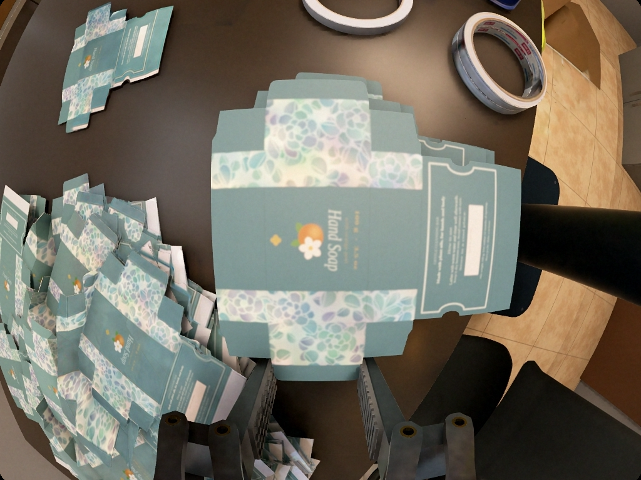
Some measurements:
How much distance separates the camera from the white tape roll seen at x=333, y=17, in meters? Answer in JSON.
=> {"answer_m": 0.163}
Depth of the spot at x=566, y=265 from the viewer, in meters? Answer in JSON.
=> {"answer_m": 0.370}
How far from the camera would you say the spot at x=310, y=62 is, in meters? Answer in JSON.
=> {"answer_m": 0.180}
